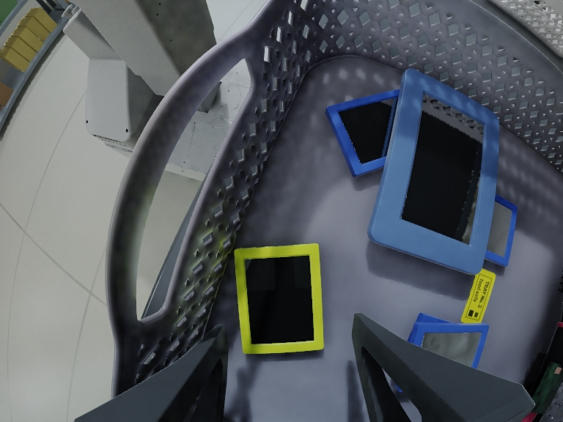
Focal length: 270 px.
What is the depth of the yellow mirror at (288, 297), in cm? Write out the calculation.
True size: about 4.0 cm
Endpoints: (238, 301), (321, 296)
Size in the image = sqrt((321 - 238)^2 + (301 - 296)^2) = 83 px
Distance from the camera = focal length * true size / size in the image = 270 * 4.0 / 83 = 13.0 cm
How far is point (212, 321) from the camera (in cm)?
12.7
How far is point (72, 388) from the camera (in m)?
0.888
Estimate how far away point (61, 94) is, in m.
1.064
